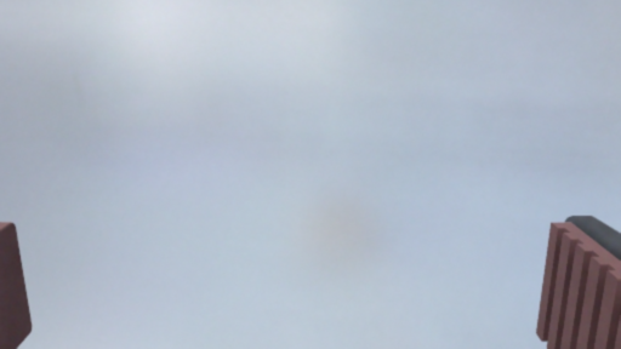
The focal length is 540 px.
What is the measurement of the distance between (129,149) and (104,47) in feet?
0.31

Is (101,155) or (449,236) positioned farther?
(101,155)

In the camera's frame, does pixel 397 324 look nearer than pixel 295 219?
Yes

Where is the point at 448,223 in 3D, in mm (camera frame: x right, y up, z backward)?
(79, -28, -310)

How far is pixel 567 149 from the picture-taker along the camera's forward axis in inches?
13.39

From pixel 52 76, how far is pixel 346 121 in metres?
0.20

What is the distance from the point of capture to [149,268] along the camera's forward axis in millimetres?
293

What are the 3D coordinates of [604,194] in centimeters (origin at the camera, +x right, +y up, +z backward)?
(17.6, -1.2, -32.2)

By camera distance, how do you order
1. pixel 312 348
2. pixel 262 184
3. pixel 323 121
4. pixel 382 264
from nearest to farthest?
pixel 312 348 < pixel 382 264 < pixel 262 184 < pixel 323 121

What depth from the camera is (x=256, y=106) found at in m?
0.36

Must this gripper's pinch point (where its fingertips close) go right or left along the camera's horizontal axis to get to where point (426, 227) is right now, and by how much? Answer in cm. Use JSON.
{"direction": "right", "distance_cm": 7.1}

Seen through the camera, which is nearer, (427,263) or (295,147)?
(427,263)

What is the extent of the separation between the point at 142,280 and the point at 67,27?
21.6cm

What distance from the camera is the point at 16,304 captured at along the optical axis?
0.08 metres

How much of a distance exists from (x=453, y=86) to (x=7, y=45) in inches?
12.46

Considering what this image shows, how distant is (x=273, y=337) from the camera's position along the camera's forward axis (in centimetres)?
27.4

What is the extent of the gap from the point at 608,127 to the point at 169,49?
0.30 meters

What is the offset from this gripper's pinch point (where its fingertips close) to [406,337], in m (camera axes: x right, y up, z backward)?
(0.053, -0.071, -0.175)

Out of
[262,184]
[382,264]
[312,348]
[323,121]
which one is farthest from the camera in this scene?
[323,121]

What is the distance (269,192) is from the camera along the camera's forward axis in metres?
0.32

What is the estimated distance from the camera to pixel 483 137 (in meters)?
0.34

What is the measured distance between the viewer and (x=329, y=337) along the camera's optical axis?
0.27 metres

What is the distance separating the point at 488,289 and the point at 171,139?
0.21 metres

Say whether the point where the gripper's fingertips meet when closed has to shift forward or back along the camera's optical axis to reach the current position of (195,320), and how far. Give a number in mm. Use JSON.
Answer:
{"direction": "forward", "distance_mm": 179}

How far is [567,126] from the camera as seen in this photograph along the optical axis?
35.0cm

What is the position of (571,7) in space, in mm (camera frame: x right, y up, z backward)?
(201, 128, -414)

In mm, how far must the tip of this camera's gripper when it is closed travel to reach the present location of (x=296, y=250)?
203
